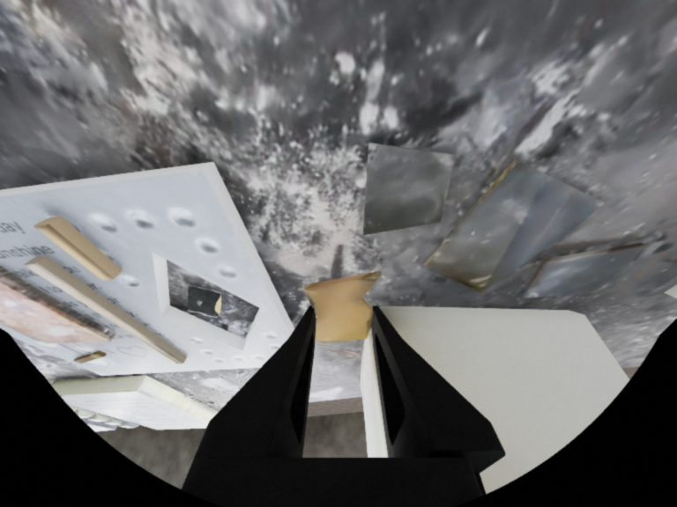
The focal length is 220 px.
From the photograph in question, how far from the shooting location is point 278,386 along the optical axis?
71 mm

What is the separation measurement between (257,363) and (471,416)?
10.18 inches

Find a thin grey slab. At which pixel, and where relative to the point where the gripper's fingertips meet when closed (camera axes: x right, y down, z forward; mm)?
(517, 207), offset (106, -65, -2)

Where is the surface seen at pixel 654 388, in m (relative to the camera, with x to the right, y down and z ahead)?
(0.015, 0.006, 0.010)

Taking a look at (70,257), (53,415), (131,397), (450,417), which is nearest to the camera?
(53,415)

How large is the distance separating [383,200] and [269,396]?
0.110 m

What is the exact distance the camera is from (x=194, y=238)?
5.31 inches

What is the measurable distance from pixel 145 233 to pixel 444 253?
0.198 m

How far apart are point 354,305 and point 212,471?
3.35 inches

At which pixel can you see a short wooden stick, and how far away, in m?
(80, 253), 0.131 m

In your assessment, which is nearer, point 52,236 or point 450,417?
point 450,417

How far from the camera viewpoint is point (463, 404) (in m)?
0.065

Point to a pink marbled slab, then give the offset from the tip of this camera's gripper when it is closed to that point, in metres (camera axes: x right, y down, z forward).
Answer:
(53,324), offset (-0.251, 0.025, 0.054)

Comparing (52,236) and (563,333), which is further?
(563,333)

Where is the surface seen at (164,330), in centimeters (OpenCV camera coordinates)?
(-17.0, 7.5, 21.0)

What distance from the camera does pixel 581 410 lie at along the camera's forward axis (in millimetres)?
136

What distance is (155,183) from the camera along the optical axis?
0.366 feet

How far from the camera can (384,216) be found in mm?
136

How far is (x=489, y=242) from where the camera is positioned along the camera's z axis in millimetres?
149

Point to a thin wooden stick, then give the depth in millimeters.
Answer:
[54, 274], 147 millimeters

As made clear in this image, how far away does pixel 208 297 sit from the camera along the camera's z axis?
0.628 ft
